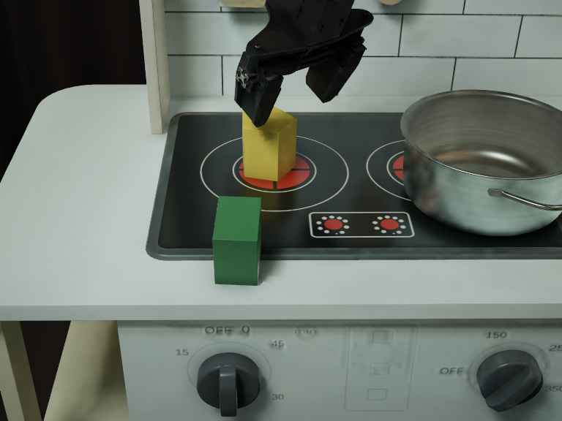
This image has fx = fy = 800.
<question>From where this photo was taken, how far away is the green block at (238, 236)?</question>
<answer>0.455 metres.</answer>
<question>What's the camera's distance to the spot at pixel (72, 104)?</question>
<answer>0.668 metres.</answer>
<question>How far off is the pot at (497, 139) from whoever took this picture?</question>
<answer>0.587 metres.</answer>
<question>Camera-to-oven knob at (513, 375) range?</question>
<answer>0.496 metres.</answer>
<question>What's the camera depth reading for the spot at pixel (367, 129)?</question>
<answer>0.631 metres.</answer>
